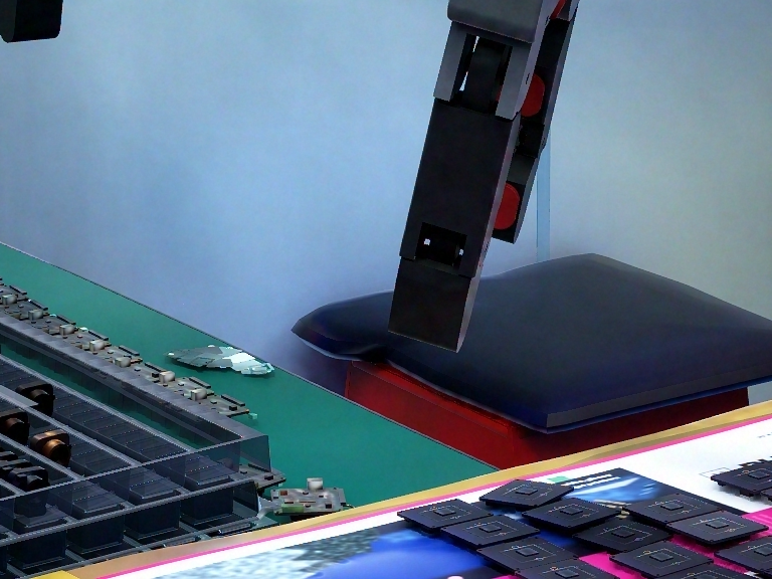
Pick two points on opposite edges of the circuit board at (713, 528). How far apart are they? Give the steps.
Real size: about 4.2 cm
Opposite edges: (676, 534), (758, 522)
Size in the image = sqrt((758 - 676)^2 + (534 - 522)^2) = 83 px
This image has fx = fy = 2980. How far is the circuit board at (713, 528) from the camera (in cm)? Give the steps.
Depth = focal length * real size / size in the image = 2980 * 4.2 / 83 = 150.8 cm
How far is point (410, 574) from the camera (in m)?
1.48
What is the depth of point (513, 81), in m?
1.47
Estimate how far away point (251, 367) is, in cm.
193.1
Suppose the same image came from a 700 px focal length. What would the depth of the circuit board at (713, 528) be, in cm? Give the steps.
Depth = focal length * real size / size in the image = 700 * 4.2 / 83 = 35.4 cm
